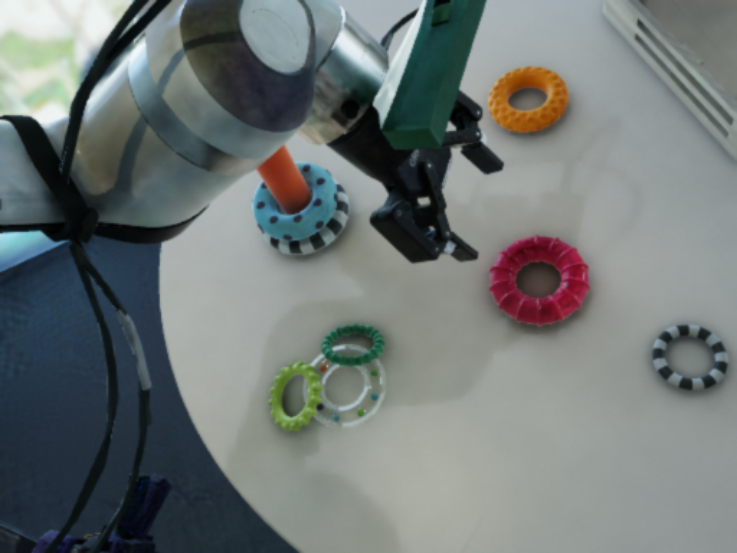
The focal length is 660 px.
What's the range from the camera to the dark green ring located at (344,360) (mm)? around 630 mm
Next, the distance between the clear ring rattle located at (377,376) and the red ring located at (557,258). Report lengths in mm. around 208 mm
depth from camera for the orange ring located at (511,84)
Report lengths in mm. around 757 mm
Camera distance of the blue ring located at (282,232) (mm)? around 703 mm
